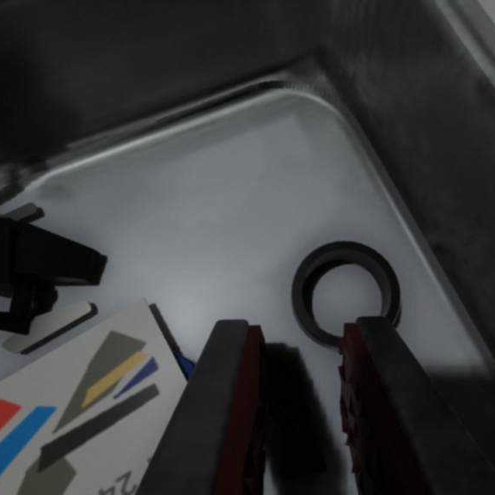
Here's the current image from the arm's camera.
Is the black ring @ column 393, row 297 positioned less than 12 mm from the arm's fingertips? No.
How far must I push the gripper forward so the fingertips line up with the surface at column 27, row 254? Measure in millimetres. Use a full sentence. Along the tool axis, the surface at column 27, row 254 sits beyond the tool tip by 21 mm.
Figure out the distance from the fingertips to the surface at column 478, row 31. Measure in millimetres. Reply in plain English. Straight-line range from the fingertips to the surface at column 478, row 31: 65 mm.
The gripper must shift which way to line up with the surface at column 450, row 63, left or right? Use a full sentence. The surface at column 450, row 63 is positioned to the gripper's right.
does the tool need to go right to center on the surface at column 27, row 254 No.
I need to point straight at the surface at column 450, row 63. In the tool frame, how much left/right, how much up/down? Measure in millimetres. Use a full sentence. To line the gripper up with the surface at column 450, row 63 in its own frame, it should move 27 mm to the right and 51 mm up.
